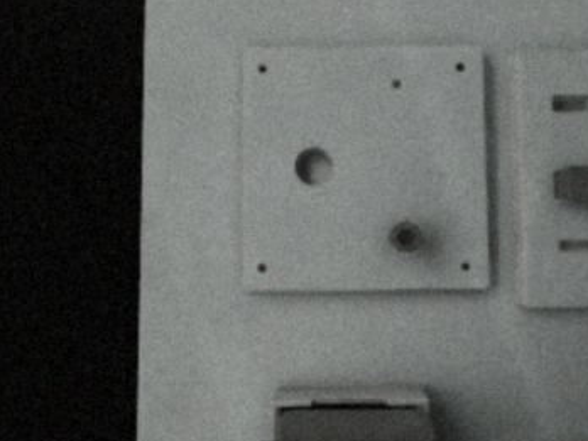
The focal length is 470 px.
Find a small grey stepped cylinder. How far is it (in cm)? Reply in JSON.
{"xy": [399, 235], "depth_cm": 19.6}
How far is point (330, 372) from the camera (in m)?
0.21
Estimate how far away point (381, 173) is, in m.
0.21
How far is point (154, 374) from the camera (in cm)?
21.5
